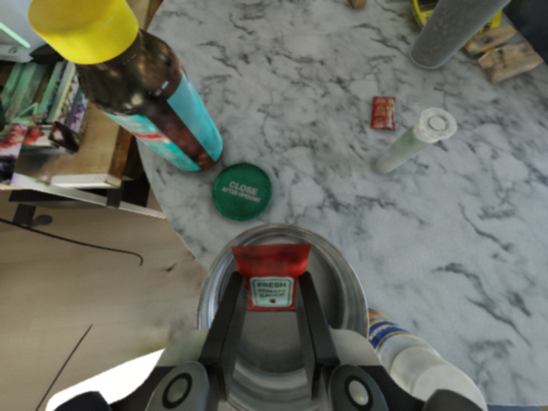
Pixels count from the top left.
Of the wooden block at pixel (497, 33) and the round green lid at pixel (244, 189), the one in front from the camera's view is the round green lid.
Point (393, 95) and the small white tube at pixel (407, 144) differ in depth, and the closer of them is the small white tube at pixel (407, 144).
The distance between the camera and the cup at pixel (431, 51) comes out to 10.1 inches.
The distance from the camera to point (378, 163) is 8.9 inches.
Relative to the camera, point (158, 188) sits at a depth of 9.4 inches.
From the cup at pixel (431, 51) to the round green lid at pixel (244, 189) it is 14.7 inches.
